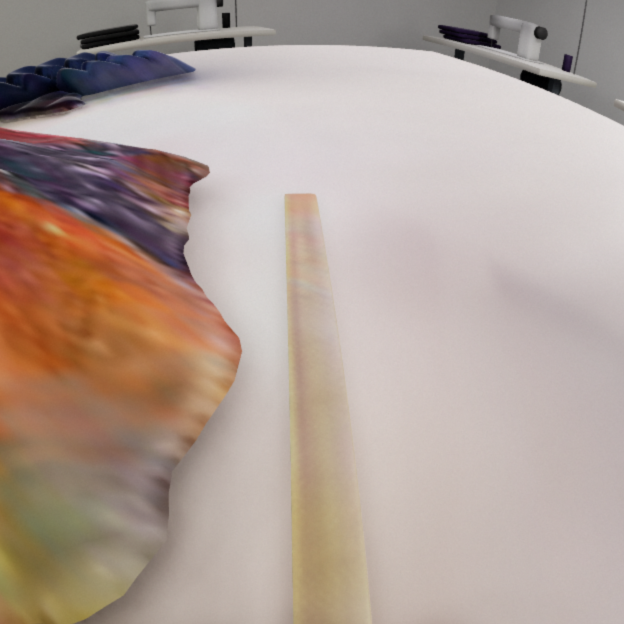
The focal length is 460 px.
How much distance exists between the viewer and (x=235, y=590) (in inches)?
4.27

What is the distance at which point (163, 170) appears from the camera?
0.877ft

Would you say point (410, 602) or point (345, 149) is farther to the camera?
point (345, 149)

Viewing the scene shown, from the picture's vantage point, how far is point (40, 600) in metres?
0.081

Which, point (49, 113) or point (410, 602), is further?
point (49, 113)

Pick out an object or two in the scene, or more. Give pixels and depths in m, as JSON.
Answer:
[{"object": "dark blue cloth", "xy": [89, 84], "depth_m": 0.608}]

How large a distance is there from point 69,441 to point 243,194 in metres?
0.225

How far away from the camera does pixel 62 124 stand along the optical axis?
48.9 centimetres

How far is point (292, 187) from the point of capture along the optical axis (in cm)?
31.3

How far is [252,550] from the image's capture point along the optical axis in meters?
0.119

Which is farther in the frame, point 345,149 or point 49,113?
point 49,113

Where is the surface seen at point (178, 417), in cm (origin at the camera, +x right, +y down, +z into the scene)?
(-3.9, 3.1, 13.0)

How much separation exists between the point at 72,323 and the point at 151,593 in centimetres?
8.5

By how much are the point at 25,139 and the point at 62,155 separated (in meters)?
0.043

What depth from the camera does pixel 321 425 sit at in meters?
0.152

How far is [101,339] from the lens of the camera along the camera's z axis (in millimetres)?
131

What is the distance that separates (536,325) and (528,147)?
0.340m

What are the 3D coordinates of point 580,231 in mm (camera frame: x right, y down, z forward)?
(197, -63, 298)
